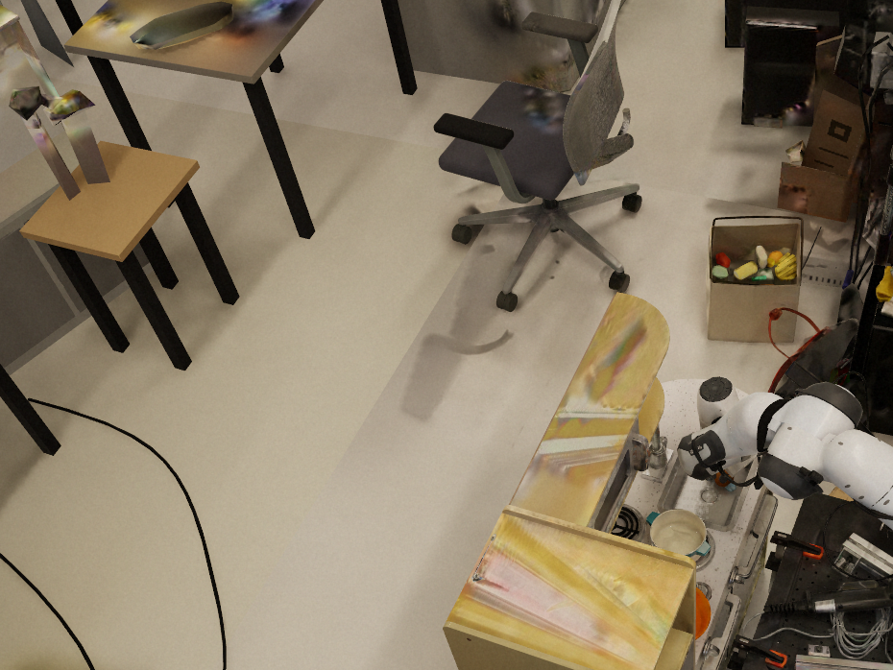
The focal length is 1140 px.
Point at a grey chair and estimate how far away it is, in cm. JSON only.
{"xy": [497, 137], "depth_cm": 336.1}
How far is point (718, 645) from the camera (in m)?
2.602
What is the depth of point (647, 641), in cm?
200.9
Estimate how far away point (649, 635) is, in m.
2.014
